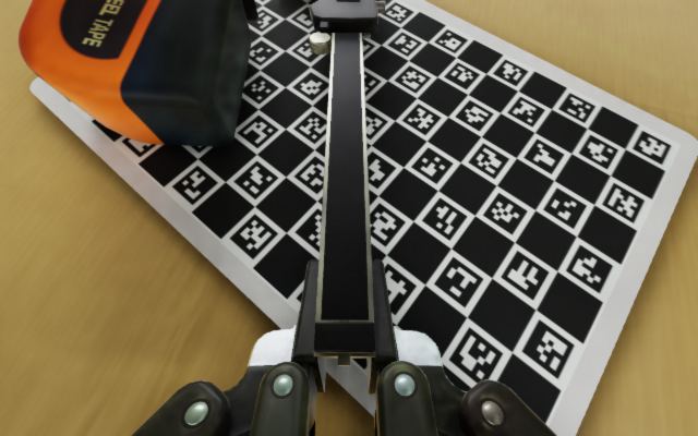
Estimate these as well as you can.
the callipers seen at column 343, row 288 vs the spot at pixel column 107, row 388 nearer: the callipers seen at column 343, row 288
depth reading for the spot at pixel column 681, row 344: 122 millimetres
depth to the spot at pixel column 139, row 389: 114 millimetres
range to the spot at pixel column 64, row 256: 133 millimetres
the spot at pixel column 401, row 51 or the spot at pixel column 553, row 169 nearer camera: the spot at pixel column 553, row 169
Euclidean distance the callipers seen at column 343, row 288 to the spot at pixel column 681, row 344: 146 millimetres
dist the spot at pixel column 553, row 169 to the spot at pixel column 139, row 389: 204 millimetres
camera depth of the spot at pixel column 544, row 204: 139 millimetres
